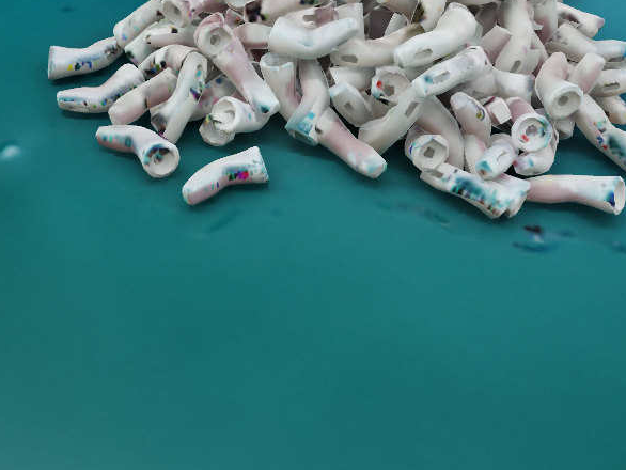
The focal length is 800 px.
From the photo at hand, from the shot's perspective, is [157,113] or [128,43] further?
[128,43]

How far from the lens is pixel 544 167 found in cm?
19.3

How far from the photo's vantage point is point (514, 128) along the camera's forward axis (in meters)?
0.189

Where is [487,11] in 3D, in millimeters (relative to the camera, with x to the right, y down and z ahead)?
(45, -58, 213)

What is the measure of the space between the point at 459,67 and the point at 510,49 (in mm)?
28

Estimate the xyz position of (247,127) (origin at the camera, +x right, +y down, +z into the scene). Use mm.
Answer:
(-16, -26, 197)

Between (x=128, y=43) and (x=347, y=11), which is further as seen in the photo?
(x=128, y=43)

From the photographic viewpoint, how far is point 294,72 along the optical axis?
196mm

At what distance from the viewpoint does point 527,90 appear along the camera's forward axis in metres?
0.201

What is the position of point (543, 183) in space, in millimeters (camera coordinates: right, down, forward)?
(53, -12, 193)

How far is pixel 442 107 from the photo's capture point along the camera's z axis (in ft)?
0.636

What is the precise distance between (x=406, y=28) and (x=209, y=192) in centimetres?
6.1

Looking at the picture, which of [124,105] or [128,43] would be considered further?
[128,43]

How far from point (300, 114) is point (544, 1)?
7.5 cm

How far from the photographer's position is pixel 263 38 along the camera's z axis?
0.648ft

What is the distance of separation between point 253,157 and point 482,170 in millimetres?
52

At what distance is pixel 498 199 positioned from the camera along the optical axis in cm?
18.6

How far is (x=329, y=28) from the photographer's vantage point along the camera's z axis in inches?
7.38

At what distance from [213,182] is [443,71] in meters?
0.058

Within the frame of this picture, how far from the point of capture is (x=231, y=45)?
195 mm

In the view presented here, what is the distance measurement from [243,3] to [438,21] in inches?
2.03
